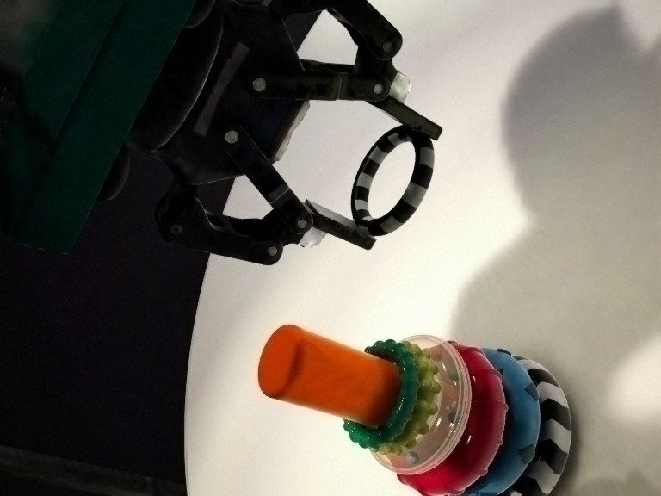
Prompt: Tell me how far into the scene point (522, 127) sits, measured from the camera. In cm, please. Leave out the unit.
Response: 59.5

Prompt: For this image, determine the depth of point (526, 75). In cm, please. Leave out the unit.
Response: 61.4

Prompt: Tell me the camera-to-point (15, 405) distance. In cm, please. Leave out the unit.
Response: 132.2

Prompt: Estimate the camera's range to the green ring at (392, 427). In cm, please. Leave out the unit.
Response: 40.5

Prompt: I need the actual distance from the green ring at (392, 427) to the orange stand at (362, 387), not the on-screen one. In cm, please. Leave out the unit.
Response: 2.8

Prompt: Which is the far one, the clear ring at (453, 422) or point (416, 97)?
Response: point (416, 97)

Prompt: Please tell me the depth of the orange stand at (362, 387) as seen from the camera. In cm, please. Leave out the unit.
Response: 40.2

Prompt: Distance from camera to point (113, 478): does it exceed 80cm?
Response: yes

